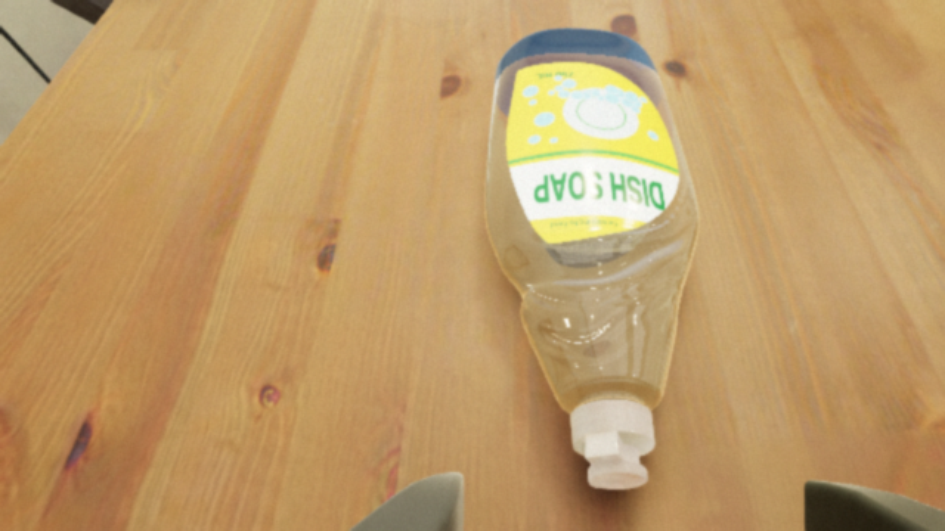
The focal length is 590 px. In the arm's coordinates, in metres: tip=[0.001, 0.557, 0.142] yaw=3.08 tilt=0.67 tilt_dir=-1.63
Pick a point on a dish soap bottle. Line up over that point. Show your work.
Dish soap bottle: pixel (583, 130)
Spot straight below the gripper: below the picture
Gap right in the picture ≈ 0.006 m
Gap up in the picture ≈ 0.184 m
Picture right, in the arm's axes = (cos(yaw), sin(yaw)) = (cos(3.08), sin(3.08)) = (-0.998, 0.062)
Picture up, in the arm's axes = (-sin(yaw), cos(yaw)) = (-0.062, -0.998)
Move = gap right × picture right + gap up × picture up = 0.006 × (-0.998, 0.062) + 0.184 × (-0.062, -0.998) = (-0.017, -0.183) m
New position = tip + move = (0.001, 0.557) + (-0.017, -0.183) = (-0.016, 0.374) m
Length of the move = √((-0.017)² + (-0.183)²) = 0.184 m
Already lined up (within 0.02 m)? 0.184 ≥ 0.02, so no
